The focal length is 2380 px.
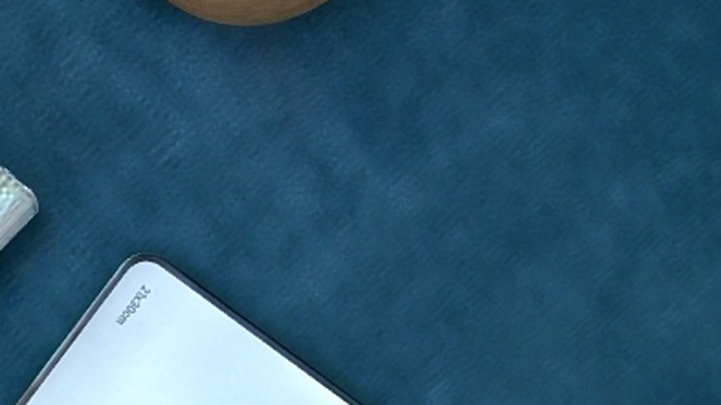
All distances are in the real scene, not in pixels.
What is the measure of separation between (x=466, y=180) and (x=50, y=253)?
187 mm

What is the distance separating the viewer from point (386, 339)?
1037mm

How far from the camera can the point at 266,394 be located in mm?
1029

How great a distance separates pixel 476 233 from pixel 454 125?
0.049 m

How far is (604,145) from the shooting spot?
104.7cm

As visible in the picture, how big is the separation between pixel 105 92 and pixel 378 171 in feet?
0.419

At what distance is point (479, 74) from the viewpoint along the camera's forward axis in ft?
3.459

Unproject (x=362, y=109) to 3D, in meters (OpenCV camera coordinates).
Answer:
(0.001, -0.041, 1.054)

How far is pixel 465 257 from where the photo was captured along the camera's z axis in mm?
1041

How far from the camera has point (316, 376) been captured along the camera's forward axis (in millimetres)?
1030

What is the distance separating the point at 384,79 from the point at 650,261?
141 mm

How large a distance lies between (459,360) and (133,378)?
0.466 feet

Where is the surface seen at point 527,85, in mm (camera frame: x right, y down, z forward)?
(74, -52, 1052)

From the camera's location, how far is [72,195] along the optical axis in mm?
1053

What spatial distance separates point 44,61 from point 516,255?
22.8cm

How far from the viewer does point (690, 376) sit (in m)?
1.028

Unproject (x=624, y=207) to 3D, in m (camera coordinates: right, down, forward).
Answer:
(0.115, 0.002, 1.042)

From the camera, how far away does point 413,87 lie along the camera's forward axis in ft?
3.460
